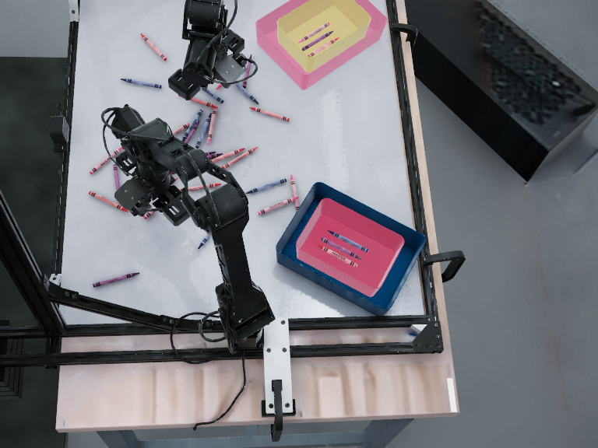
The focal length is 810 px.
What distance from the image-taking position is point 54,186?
8.297 feet

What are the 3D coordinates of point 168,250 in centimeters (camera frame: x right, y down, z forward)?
(-26.6, 5.5, 165.6)

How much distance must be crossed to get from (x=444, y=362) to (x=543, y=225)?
1161 millimetres

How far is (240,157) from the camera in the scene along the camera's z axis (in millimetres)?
1751

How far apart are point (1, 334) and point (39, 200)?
103.6cm

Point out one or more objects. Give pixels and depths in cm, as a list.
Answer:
- pink box [381,254]: 167.7 cm
- yellow box [352,16]: 190.9 cm

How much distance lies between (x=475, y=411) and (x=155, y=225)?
1.179 metres

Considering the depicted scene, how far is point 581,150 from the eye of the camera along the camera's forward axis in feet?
9.027

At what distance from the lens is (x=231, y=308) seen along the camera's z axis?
141.8 cm

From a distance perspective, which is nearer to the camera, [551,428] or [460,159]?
[551,428]

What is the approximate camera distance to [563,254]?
2581 mm

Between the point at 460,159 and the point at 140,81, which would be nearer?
the point at 140,81

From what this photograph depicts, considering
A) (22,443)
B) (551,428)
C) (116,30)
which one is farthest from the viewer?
(551,428)

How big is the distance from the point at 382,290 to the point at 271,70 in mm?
580

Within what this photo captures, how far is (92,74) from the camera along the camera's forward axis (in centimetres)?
181.8

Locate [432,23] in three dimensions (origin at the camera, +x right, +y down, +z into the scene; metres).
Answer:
(0.439, -0.660, 2.675)

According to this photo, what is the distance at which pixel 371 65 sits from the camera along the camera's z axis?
6.197 ft

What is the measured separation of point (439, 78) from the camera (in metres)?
2.720
